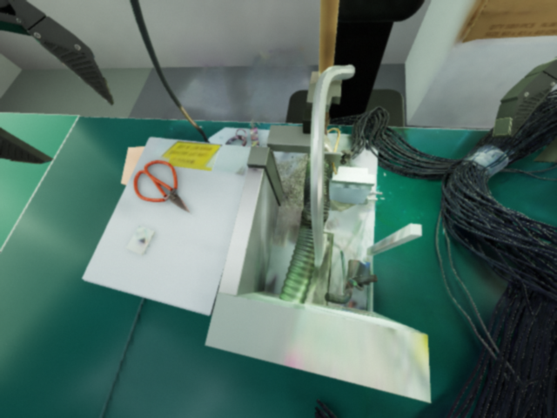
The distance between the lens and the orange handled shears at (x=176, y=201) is 29.3 cm.
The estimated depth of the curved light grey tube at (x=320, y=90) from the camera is 13.9 cm.
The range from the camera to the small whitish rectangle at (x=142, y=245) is 28.2 cm.
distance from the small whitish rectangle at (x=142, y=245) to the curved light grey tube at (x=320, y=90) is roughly 28.5 cm
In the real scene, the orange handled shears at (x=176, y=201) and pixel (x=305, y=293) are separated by 21.9 cm, point to point.
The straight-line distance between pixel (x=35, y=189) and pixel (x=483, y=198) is 103.8 cm.
